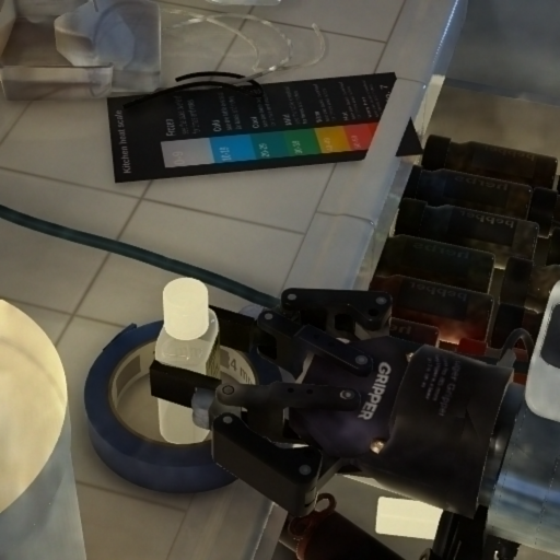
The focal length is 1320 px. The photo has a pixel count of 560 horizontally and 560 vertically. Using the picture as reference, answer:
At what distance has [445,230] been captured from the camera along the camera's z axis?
41.54 inches

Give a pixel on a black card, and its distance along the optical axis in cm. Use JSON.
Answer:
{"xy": [228, 135], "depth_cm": 90.8}

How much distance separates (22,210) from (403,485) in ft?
1.112

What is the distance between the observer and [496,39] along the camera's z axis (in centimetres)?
113.4

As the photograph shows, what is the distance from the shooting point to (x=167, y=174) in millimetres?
876

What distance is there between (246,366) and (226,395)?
7.7cm

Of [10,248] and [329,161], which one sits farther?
[329,161]

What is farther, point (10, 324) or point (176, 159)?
point (176, 159)

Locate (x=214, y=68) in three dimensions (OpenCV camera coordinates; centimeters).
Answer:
(-4.8, -15.5, 96.8)

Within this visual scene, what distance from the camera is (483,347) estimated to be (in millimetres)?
956

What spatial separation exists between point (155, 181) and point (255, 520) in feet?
0.923

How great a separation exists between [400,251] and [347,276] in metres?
0.228

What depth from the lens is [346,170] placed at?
2.908 feet

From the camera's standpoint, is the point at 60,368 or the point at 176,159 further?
the point at 176,159

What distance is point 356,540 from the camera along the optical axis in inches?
32.99

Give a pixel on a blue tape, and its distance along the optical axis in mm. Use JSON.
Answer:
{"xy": [104, 418], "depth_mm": 696}

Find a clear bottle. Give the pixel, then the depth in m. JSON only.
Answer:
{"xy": [205, 349], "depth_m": 0.673}

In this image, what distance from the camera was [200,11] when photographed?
1.022 meters

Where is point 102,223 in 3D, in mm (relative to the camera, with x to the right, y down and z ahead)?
(-113, -36, 843)

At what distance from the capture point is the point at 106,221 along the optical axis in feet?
2.770
